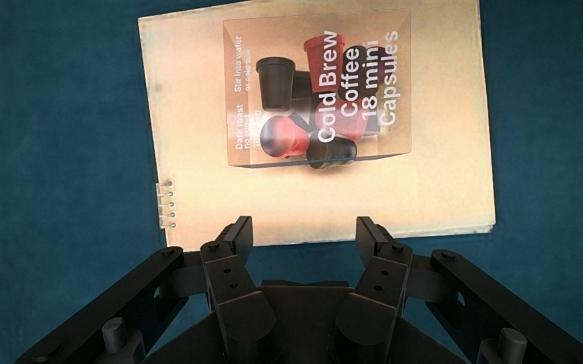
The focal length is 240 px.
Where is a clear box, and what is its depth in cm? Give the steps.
Position in the image: (288, 97)
Opposite edges: (225, 93), (411, 87)
Size in pixels = √((411 − 225)² + (93 − 87)²) = 186 px
Real size ≈ 11.2 cm
Depth = focal length × real size ÷ size in pixels = 240 × 11.2 ÷ 186 = 14.5 cm
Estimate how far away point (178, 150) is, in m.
0.219
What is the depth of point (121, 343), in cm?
6.7
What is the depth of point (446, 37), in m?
0.205
